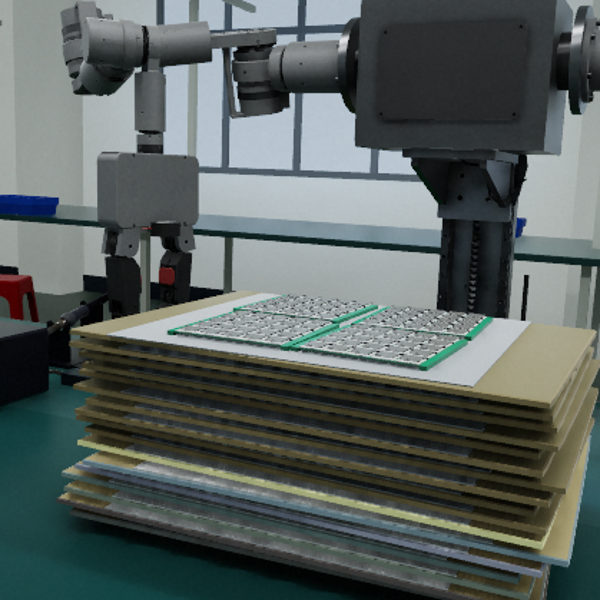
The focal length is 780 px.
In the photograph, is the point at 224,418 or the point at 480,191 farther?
the point at 480,191

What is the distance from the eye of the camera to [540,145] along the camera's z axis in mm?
1201

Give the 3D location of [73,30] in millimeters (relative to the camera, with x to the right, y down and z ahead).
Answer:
(-400, -476, 1389)

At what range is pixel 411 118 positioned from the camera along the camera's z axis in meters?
1.282

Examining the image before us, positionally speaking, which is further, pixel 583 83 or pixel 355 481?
pixel 583 83

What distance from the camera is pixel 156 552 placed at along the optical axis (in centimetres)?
60.1

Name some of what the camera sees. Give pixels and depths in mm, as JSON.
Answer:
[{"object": "panel", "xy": [383, 344], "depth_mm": 575}]

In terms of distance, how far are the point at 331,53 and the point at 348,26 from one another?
58 mm

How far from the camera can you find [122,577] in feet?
1.843

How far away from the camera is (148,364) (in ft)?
1.966

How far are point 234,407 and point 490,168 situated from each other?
33.77 inches

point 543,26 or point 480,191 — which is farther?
point 480,191

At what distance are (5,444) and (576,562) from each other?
22.45 inches

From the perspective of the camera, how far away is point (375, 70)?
130.3cm

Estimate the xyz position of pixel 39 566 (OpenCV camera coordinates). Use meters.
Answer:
(-0.191, 0.195, 0.574)

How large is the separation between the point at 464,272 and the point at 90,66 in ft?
2.639

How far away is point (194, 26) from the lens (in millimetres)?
1429

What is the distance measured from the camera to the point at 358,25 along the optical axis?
1364mm
